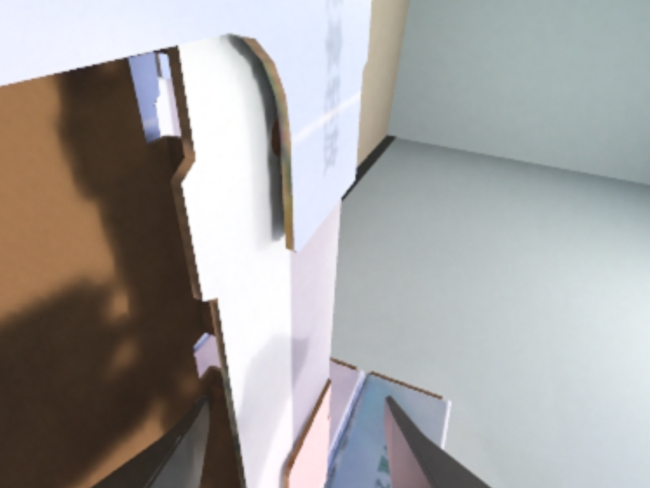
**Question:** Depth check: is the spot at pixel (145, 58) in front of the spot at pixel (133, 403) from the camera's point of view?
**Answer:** yes

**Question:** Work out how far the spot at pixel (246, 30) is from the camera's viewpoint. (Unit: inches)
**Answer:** 2.8 in

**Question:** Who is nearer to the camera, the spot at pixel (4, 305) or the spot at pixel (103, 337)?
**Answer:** the spot at pixel (4, 305)

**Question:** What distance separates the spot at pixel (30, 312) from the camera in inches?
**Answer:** 5.7 in

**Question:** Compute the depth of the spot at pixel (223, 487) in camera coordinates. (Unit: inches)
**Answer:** 10.4 in

